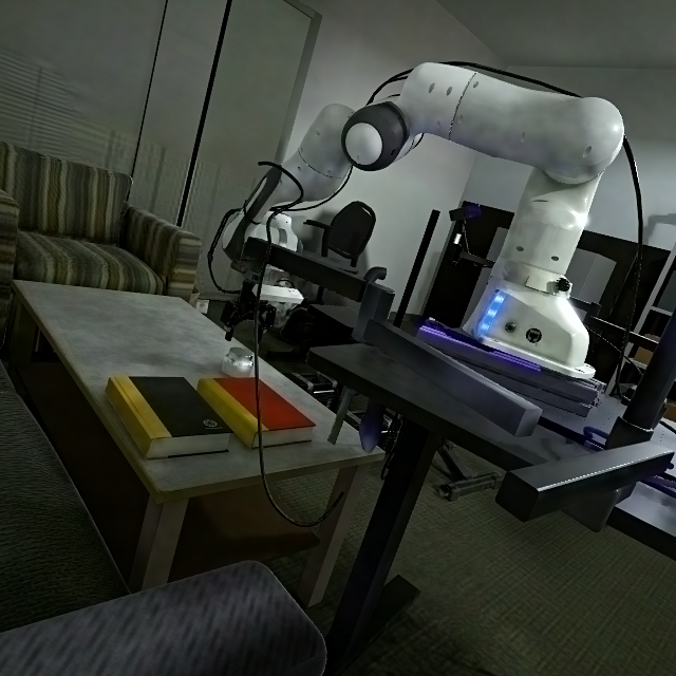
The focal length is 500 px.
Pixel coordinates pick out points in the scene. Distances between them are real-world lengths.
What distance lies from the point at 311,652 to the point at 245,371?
0.986 m

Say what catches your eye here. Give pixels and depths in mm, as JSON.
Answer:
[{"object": "black book", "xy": [162, 427], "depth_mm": 894}, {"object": "silver jar", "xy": [242, 367], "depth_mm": 1322}]

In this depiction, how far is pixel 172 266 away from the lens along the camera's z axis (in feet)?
7.379

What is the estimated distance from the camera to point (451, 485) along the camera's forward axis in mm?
2006

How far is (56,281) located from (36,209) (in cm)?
52.9

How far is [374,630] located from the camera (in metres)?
1.158

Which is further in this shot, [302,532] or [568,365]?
[302,532]

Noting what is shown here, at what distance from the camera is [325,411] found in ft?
4.271

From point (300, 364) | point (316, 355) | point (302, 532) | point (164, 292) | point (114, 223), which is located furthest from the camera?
point (300, 364)

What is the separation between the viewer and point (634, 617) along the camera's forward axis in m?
1.629

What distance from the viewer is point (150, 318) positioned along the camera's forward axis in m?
1.581

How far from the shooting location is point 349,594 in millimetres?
1049

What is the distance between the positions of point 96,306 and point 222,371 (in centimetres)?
49.7

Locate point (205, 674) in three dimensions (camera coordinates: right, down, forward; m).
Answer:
(-0.088, 0.222, 0.333)

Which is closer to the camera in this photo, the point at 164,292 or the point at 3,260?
the point at 3,260

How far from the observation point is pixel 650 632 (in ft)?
5.185

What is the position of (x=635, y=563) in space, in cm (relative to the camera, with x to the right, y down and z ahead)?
(115.8, 87.8, 196.7)

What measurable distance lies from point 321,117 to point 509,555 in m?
1.553
